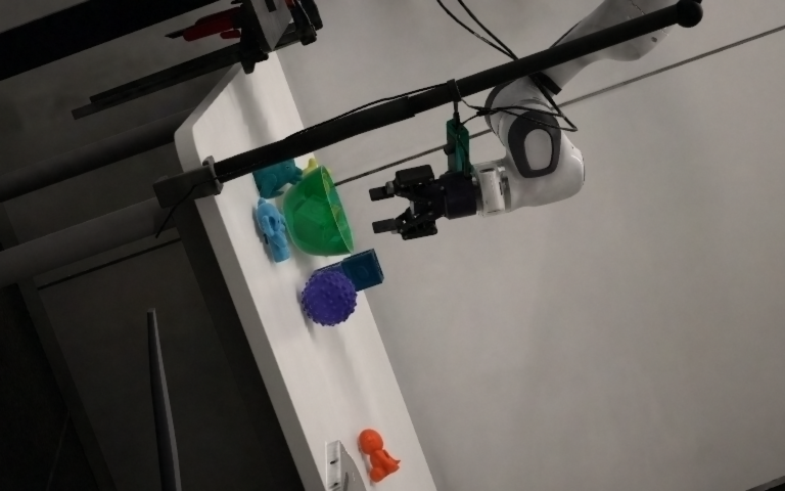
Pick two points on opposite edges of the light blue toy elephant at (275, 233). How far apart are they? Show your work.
True size ≈ 9.7 cm
Opposite edges: (262, 197), (285, 259)
Apparent size = √((285 − 262)² + (259 − 197)²) = 66 px
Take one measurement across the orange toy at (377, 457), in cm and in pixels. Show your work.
True size ≈ 7.9 cm
Opposite edges: (361, 431), (388, 474)
Apparent size = √((388 − 361)² + (474 − 431)²) = 51 px
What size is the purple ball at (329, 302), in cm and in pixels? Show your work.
True size ≈ 8.3 cm
Opposite edges: (329, 272), (329, 326)
Apparent size = 326 − 272 = 54 px
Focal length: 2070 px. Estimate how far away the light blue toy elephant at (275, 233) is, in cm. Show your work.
Depth = focal length × true size / apparent size = 2070 × 9.7 / 66 = 304.2 cm
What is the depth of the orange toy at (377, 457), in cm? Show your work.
Depth = focal length × true size / apparent size = 2070 × 7.9 / 51 = 320.6 cm
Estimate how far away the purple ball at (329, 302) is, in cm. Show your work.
Depth = focal length × true size / apparent size = 2070 × 8.3 / 54 = 318.2 cm
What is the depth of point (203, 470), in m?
4.11
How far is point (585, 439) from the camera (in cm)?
406.3
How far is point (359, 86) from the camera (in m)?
3.94
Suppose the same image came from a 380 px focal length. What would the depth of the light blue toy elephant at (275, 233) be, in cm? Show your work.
Depth = focal length × true size / apparent size = 380 × 9.7 / 66 = 55.8 cm
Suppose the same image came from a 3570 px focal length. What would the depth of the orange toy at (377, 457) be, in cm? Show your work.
Depth = focal length × true size / apparent size = 3570 × 7.9 / 51 = 553.0 cm
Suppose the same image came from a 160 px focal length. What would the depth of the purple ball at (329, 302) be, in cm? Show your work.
Depth = focal length × true size / apparent size = 160 × 8.3 / 54 = 24.6 cm
